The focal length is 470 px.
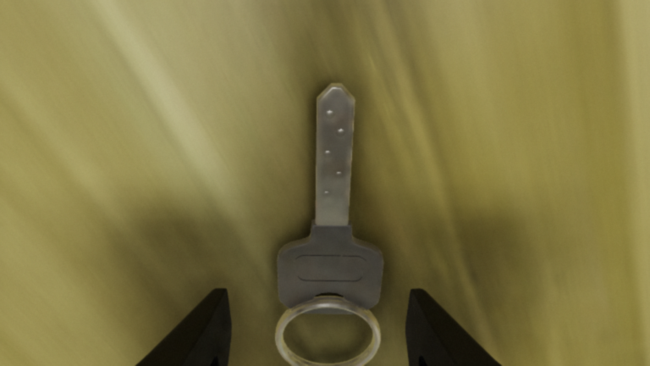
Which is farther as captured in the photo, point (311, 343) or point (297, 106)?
point (311, 343)

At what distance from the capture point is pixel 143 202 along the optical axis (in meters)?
0.109

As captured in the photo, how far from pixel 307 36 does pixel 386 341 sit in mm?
87

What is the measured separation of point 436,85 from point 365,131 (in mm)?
17

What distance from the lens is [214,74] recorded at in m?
0.093

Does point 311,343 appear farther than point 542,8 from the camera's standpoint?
Yes

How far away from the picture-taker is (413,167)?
0.104 m

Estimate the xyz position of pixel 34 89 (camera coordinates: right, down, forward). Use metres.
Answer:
(-0.059, -0.019, 0.095)

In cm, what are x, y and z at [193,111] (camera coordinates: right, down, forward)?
(-2.7, -1.5, 9.7)

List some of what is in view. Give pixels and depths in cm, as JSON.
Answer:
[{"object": "keyring", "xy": [333, 235], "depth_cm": 10.9}]

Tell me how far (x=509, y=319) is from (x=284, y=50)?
0.094 metres

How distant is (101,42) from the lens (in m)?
0.090

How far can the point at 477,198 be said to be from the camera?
10.8cm

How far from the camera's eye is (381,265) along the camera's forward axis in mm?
114

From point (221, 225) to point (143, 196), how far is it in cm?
1.9

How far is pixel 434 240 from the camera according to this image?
0.375 ft

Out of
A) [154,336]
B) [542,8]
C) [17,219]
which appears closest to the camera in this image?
[542,8]

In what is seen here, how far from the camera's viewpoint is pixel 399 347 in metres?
0.134
